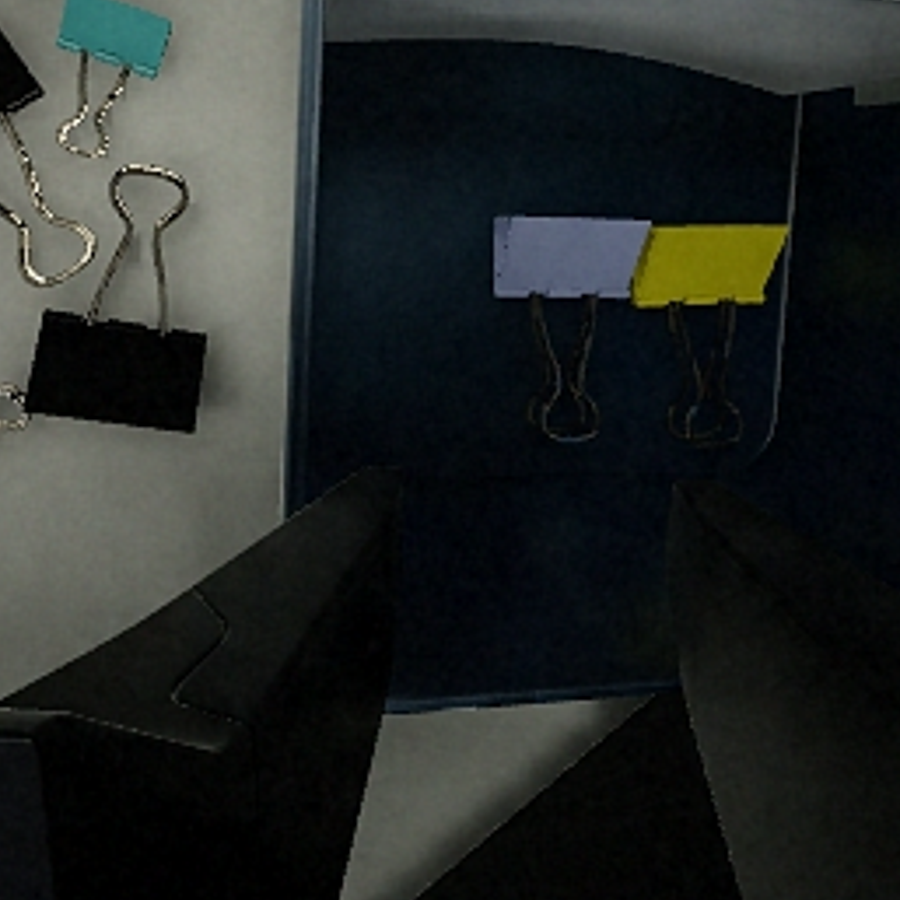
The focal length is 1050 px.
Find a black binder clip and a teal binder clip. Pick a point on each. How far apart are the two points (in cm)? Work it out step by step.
Black binder clip: at (155, 372), depth ≈ 21.9 cm
Teal binder clip: at (127, 29), depth ≈ 21.3 cm
Gap in the image plane ≈ 7.0 cm
Depth gap = 21.9 - 21.3 = 0.6 cm
Straight-line distance = sqrt(gap in the image plane^2 + depth gap^2) = sqrt(7.0^2 + 0.6^2) = 7.0 cm
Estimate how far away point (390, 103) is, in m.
0.231
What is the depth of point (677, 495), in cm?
10.4
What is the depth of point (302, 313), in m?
0.133
